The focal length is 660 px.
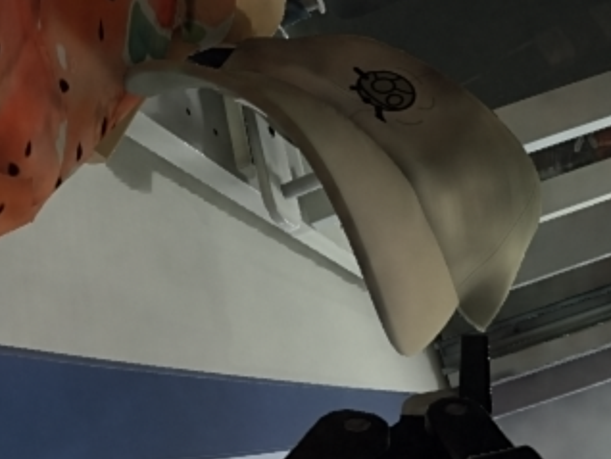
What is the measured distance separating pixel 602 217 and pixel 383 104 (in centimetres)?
72.7

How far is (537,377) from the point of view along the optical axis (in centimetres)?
98.9

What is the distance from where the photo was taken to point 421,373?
91.3cm

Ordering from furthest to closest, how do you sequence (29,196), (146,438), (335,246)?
(335,246) > (146,438) > (29,196)

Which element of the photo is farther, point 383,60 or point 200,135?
point 200,135

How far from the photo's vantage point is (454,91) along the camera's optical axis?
0.272 metres

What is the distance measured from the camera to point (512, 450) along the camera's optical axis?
0.096m

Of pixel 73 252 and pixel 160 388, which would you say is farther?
pixel 160 388

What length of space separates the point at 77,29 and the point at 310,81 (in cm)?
9.0

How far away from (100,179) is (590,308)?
33.75 inches

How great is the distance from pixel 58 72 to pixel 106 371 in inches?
6.03

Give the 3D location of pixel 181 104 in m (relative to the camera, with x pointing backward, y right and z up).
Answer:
(-0.379, -0.073, 0.072)

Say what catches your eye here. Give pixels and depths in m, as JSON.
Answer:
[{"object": "beige cap", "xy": [385, 139], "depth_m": 0.238}]

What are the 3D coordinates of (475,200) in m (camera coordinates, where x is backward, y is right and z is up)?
(-0.262, 0.068, 0.012)

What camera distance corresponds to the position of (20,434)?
0.230 m

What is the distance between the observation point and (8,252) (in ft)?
0.866

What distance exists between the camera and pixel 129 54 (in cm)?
23.2

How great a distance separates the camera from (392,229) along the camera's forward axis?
20.4 cm
